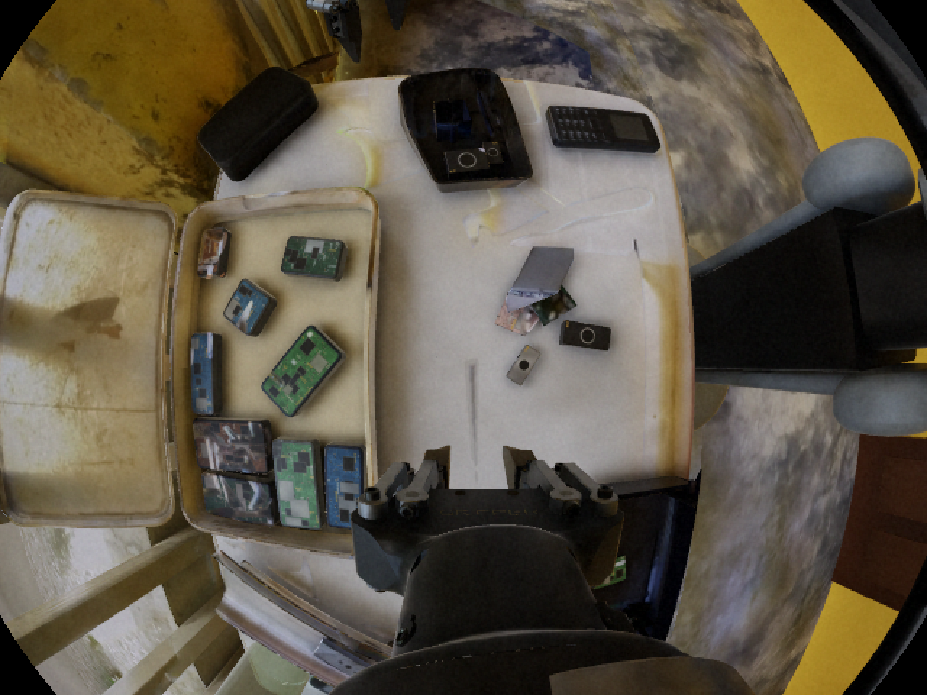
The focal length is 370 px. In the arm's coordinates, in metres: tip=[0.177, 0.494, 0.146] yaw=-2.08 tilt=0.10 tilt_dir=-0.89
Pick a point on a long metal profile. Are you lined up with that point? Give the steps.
Long metal profile: pixel (291, 626)
Where the gripper would land: (470, 429)
Gap right in the picture ~ -0.171 m
Gap up in the picture ~ -0.209 m
Picture right, in the arm's axes = (cos(yaw), sin(yaw)) = (cos(-2.08), sin(-2.08)) = (-0.487, -0.873)
Picture up, in the arm's axes = (-sin(yaw), cos(yaw)) = (0.873, -0.487)
Move = gap right * picture right + gap up * picture up = -0.171 * (-0.487, -0.873) + (-0.209) * (0.873, -0.487) = (-0.099, 0.251) m
Goal = tip + move = (0.177, 0.494) + (-0.099, 0.251) = (0.078, 0.745) m
Length of the move = sqrt((-0.099)**2 + 0.251**2) = 0.270 m
Lined up (within 0.02 m)? 0.270 >= 0.02, so no
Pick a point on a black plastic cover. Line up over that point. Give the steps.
Black plastic cover: pixel (472, 115)
Where the gripper would land: (470, 429)
Gap right in the picture ~ 0.000 m
Gap up in the picture ~ 0.291 m
Picture right, in the arm's axes = (cos(yaw), sin(yaw)) = (cos(-2.08), sin(-2.08)) = (-0.487, -0.873)
Picture up, in the arm's axes = (-sin(yaw), cos(yaw)) = (0.873, -0.487)
Move = gap right * picture right + gap up * picture up = 0.000 * (-0.487, -0.873) + 0.291 * (0.873, -0.487) = (0.254, -0.142) m
Goal = tip + move = (0.177, 0.494) + (0.254, -0.142) = (0.431, 0.352) m
Length of the move = sqrt(0.254**2 + (-0.142)**2) = 0.291 m
Already lined up (within 0.02 m)? 0.291 >= 0.02, so no
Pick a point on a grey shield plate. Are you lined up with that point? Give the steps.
Grey shield plate: pixel (533, 280)
Where the gripper would land: (470, 429)
Gap right in the picture ~ 0.051 m
Gap up in the picture ~ 0.124 m
Picture right, in the arm's axes = (cos(yaw), sin(yaw)) = (cos(-2.08), sin(-2.08)) = (-0.487, -0.873)
Picture up, in the arm's axes = (-sin(yaw), cos(yaw)) = (0.873, -0.487)
Move = gap right * picture right + gap up * picture up = 0.051 * (-0.487, -0.873) + 0.124 * (0.873, -0.487) = (0.083, -0.105) m
Goal = tip + move = (0.177, 0.494) + (0.083, -0.105) = (0.260, 0.389) m
Length of the move = sqrt(0.083**2 + (-0.105)**2) = 0.134 m
Lined up (within 0.02 m)? 0.134 >= 0.02, so no
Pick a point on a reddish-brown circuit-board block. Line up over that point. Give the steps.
Reddish-brown circuit-board block: pixel (225, 439)
Where the gripper would land: (470, 429)
Gap right in the picture ~ -0.215 m
Gap up in the picture ~ -0.018 m
Picture right, in the arm's axes = (cos(yaw), sin(yaw)) = (cos(-2.08), sin(-2.08)) = (-0.487, -0.873)
Picture up, in the arm's axes = (-sin(yaw), cos(yaw)) = (0.873, -0.487)
Move = gap right * picture right + gap up * picture up = -0.215 * (-0.487, -0.873) + (-0.018) * (0.873, -0.487) = (0.089, 0.196) m
Goal = tip + move = (0.177, 0.494) + (0.089, 0.196) = (0.266, 0.690) m
Length of the move = sqrt(0.089**2 + 0.196**2) = 0.215 m
Already lined up (within 0.02 m)? 0.215 >= 0.02, so no
